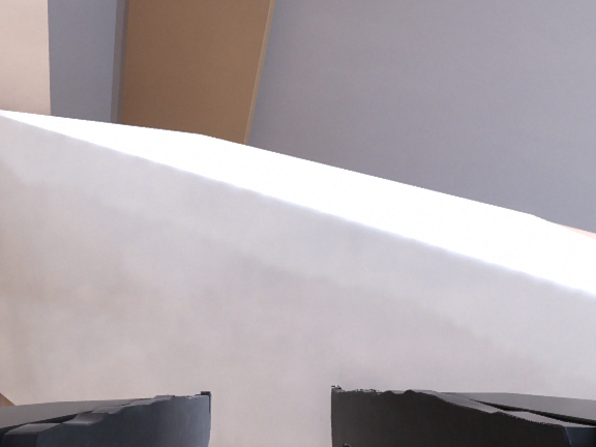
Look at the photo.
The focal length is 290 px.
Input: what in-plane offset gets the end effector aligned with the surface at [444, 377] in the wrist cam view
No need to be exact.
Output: right: 2 inches, then up: 0 inches
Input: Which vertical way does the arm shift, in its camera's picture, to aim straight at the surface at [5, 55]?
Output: up
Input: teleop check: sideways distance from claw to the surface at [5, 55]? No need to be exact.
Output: left: 6 inches
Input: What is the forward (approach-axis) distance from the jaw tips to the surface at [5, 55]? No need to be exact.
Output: 4 inches
